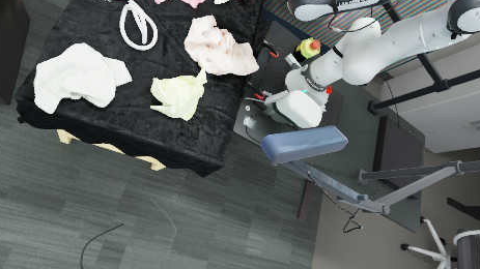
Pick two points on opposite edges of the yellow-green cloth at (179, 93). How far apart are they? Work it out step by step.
Actual size ≈ 15.5 cm
Opposite edges: (151, 92), (202, 94)
Apparent size = √((202 − 151)² + (94 − 92)²) = 51 px
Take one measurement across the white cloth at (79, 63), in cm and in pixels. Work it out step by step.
Actual size ≈ 15.4 cm
Opposite edges: (77, 43), (83, 98)
Apparent size = √((83 − 77)² + (98 − 43)²) = 55 px
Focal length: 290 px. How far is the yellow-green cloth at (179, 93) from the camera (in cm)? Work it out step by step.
Depth = focal length × actual size / apparent size = 290 × 15.5 / 51 = 88.1 cm
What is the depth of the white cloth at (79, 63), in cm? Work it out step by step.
Depth = focal length × actual size / apparent size = 290 × 15.4 / 55 = 81.2 cm
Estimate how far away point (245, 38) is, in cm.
112.8
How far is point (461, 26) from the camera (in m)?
0.679
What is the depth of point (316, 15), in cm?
76.8
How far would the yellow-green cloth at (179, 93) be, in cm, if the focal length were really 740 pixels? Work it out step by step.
Depth = focal length × actual size / apparent size = 740 × 15.5 / 51 = 224.9 cm
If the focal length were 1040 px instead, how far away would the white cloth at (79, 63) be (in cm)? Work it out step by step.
Depth = focal length × actual size / apparent size = 1040 × 15.4 / 55 = 291.2 cm
